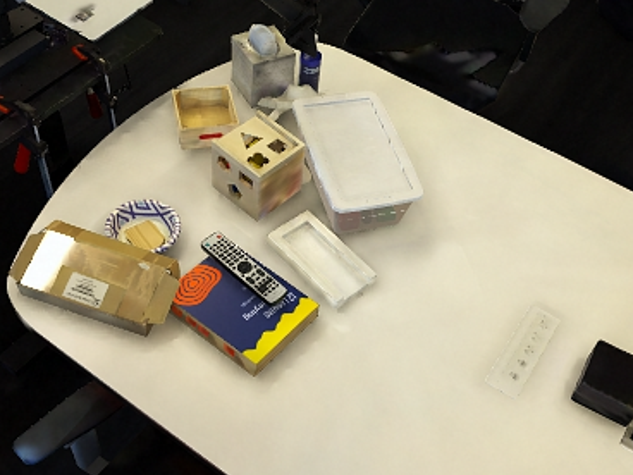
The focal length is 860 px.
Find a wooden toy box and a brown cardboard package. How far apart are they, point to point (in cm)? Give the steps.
Wooden toy box: at (265, 193), depth ≈ 180.0 cm
Brown cardboard package: at (55, 272), depth ≈ 162.7 cm
Difference across the image ≈ 40.8 cm
Depth difference = 180.0 - 162.7 = 17.3 cm
Straight-line distance = √(difference across the image² + depth difference²) = √(40.8² + 17.3²) = 44.3 cm
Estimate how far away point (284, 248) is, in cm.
178.1
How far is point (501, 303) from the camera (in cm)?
181.8
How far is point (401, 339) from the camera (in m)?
1.724
